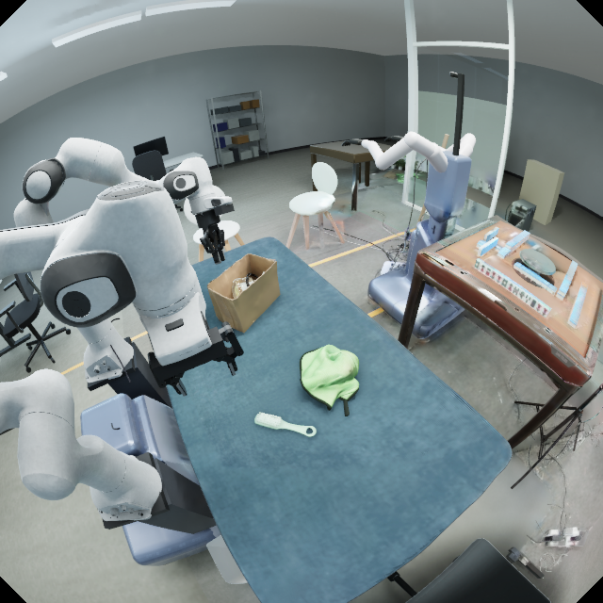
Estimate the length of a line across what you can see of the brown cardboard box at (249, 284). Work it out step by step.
Real size ≈ 29.1 cm
Edges: (217, 317), (275, 259)
Size in the image = √((275 - 217)² + (317 - 259)²) = 82 px
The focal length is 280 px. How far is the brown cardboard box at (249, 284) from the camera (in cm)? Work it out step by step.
Depth = focal length × real size / size in the image = 280 × 29.1 / 82 = 99.4 cm
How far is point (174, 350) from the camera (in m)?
0.271
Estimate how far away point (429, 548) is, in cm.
83.2
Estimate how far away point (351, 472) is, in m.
0.571
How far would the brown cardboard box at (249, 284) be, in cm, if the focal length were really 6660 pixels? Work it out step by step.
Depth = focal length × real size / size in the image = 6660 × 29.1 / 82 = 2363.5 cm
